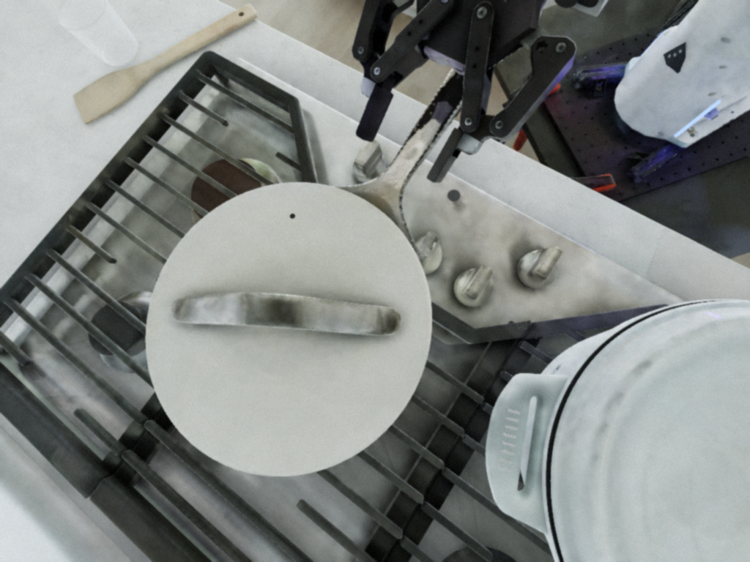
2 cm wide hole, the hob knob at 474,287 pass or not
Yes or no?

no

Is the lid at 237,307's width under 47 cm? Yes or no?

yes

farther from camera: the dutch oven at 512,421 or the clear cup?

clear cup

